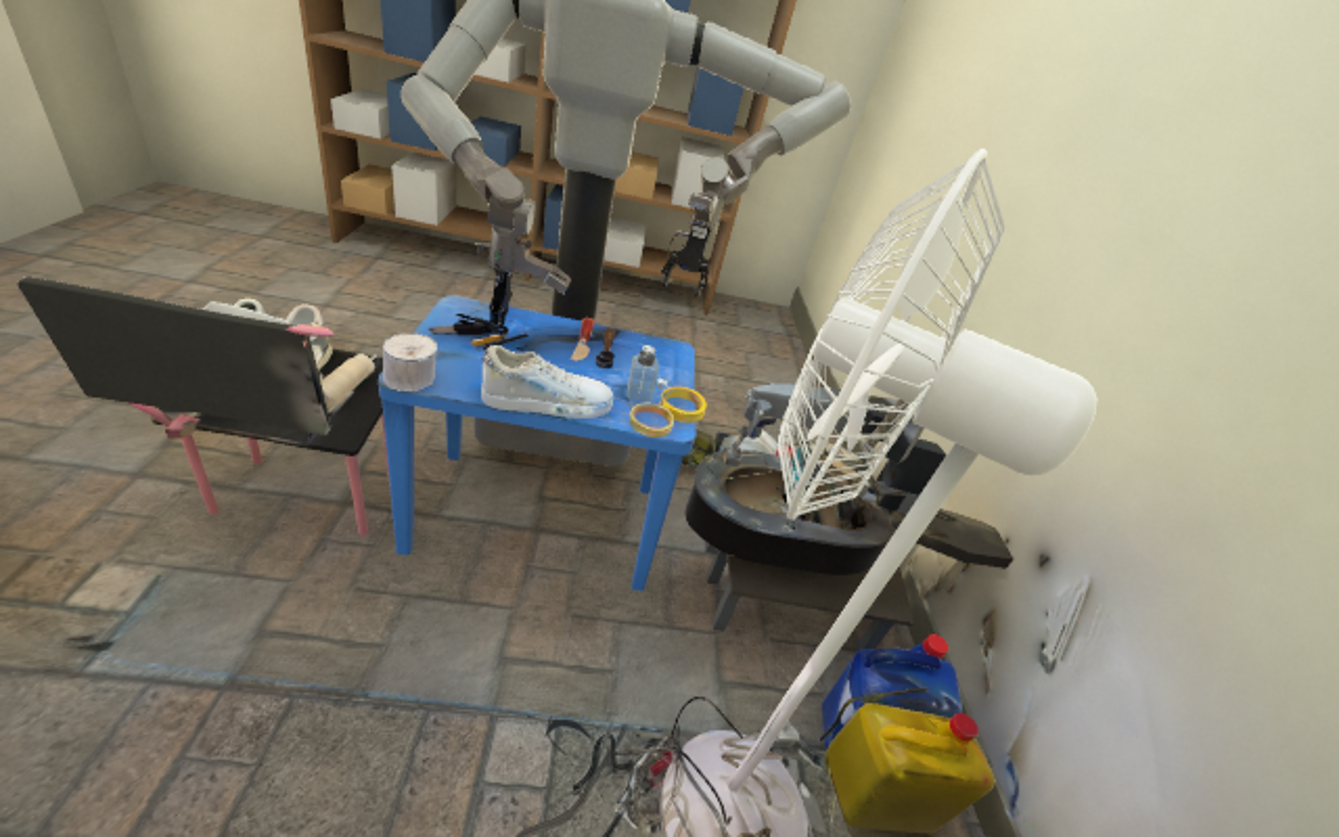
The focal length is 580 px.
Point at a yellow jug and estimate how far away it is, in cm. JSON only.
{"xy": [927, 783], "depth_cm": 103.5}
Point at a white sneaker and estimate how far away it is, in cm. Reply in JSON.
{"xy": [578, 398], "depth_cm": 115.2}
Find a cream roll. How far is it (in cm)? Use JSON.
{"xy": [346, 371], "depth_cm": 134.7}
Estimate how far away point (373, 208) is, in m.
2.656
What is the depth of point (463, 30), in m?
1.196
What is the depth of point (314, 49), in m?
2.306
